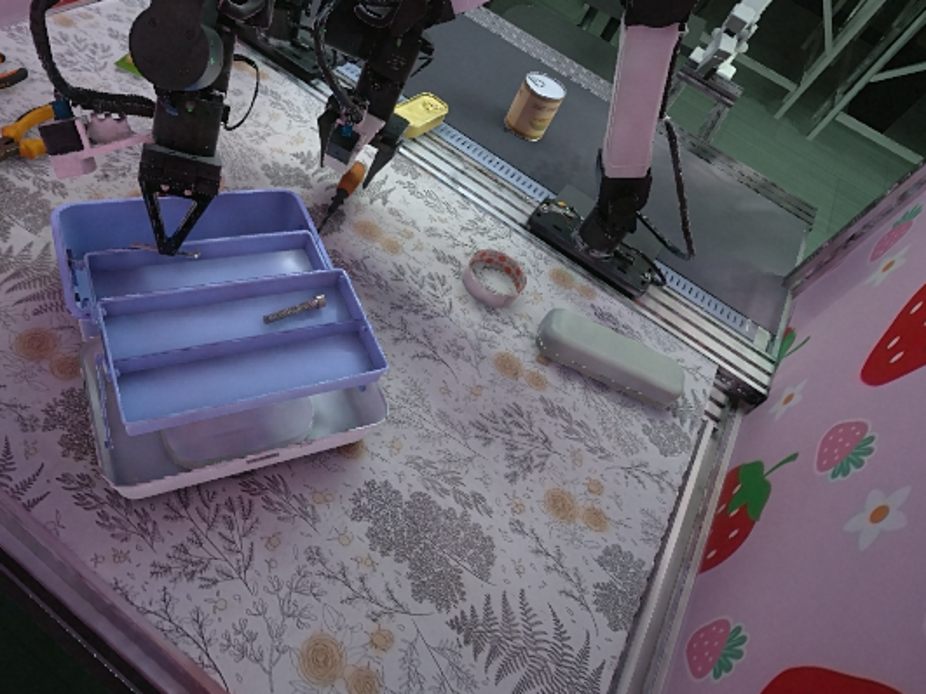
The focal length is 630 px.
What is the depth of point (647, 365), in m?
0.791
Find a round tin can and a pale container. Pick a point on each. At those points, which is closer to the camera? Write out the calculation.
Round tin can: at (534, 121), depth ≈ 106.4 cm
Pale container: at (658, 384), depth ≈ 77.9 cm
Compare the depths: 77.9 < 106.4
Closer to the camera: pale container
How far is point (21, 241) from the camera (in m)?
0.693
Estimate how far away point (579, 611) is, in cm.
61.6
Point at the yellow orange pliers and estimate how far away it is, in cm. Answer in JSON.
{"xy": [28, 119], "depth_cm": 78.3}
